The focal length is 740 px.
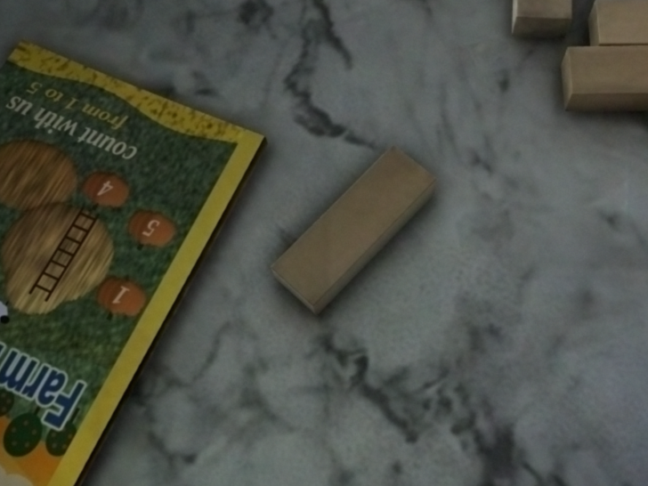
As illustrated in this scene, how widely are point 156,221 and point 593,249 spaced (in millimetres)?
186

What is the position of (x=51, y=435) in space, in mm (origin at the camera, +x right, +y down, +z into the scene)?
(-107, 76, 290)

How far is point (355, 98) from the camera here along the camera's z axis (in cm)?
34.3

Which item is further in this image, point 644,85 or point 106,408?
point 644,85

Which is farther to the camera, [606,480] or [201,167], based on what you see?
[201,167]

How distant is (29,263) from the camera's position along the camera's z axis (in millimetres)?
315

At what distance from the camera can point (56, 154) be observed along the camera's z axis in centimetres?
33.3

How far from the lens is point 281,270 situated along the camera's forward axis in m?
0.300

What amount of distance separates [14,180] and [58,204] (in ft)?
0.077

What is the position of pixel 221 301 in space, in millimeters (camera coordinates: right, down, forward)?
(-44, 25, 313)

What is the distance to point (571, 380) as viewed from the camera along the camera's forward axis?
11.35 inches

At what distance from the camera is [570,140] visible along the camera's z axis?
326 mm

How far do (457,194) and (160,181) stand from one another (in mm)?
131

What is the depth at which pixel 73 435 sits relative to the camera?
0.951 feet

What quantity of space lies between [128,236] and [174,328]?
0.148 ft

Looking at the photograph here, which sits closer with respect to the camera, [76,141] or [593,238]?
[593,238]

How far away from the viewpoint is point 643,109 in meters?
0.325
